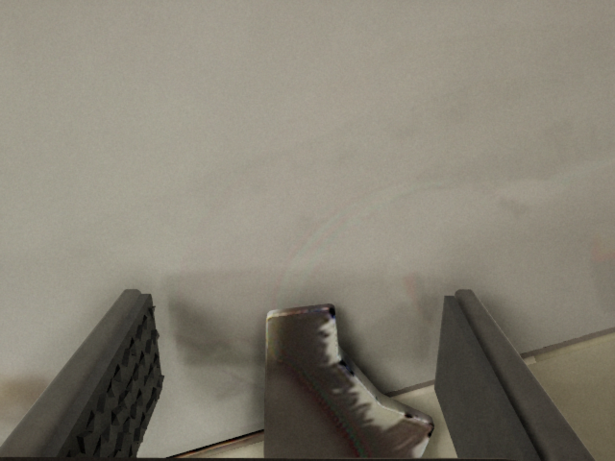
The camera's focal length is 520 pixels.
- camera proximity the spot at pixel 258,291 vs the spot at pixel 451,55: the spot at pixel 451,55
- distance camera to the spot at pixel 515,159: 106 mm
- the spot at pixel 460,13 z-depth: 94 mm
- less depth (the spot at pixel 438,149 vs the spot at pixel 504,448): the spot at pixel 504,448
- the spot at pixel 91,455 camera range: 81 mm
